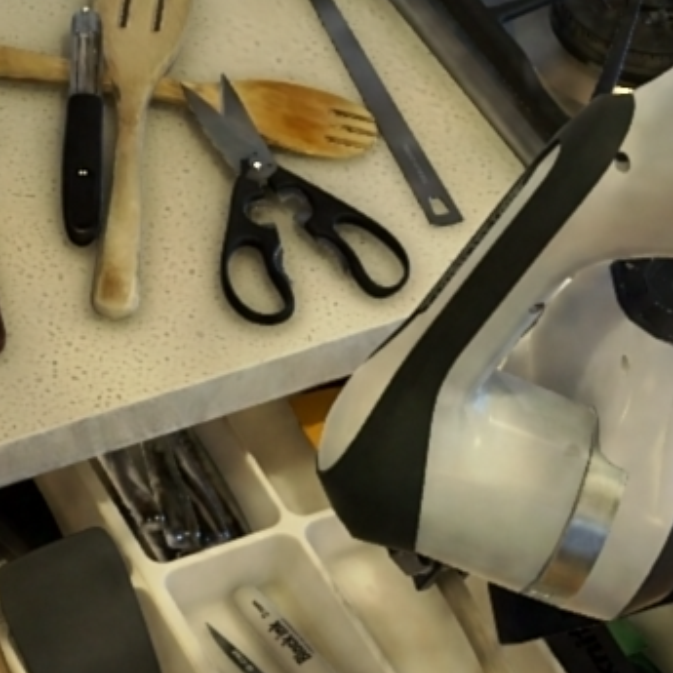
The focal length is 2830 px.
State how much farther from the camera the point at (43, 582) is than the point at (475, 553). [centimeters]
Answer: about 26 centimeters
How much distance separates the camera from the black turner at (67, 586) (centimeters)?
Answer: about 159 centimeters
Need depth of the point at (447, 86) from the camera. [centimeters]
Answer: about 178 centimeters
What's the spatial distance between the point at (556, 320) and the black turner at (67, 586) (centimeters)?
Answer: about 37 centimeters
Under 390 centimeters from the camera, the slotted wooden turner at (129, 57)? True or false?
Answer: true
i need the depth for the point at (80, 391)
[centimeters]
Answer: about 156 centimeters
